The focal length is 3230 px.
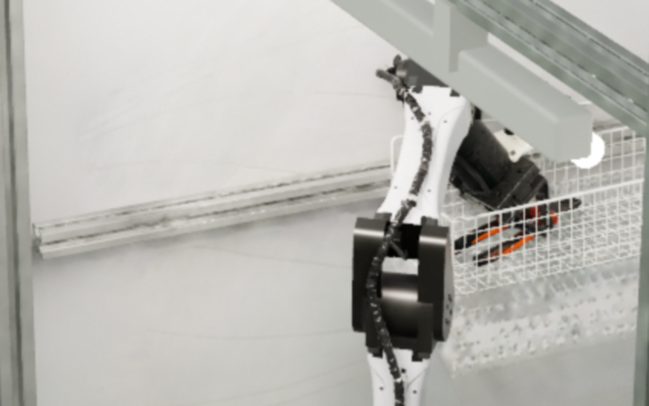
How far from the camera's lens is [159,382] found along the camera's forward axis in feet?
11.125

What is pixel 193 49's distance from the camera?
128.21 inches

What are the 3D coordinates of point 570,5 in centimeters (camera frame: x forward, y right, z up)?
(343.5, 26.2, 21.1)

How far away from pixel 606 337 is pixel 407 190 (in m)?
0.600

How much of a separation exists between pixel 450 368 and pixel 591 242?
0.210 meters

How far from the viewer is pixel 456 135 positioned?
3.174m

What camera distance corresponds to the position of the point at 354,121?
11.065 feet

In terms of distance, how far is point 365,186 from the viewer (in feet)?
11.103

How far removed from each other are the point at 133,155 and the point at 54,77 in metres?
0.129

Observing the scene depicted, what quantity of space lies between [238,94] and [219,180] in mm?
94

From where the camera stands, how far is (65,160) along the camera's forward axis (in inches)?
127.59

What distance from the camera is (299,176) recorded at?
3.364 meters

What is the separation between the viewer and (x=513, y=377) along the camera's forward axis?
359.3 centimetres

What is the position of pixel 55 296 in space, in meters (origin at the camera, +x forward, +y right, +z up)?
(3.296, -0.274, -0.095)

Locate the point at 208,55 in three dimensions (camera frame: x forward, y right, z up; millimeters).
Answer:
(3267, -117, 149)

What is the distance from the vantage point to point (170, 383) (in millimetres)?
3398
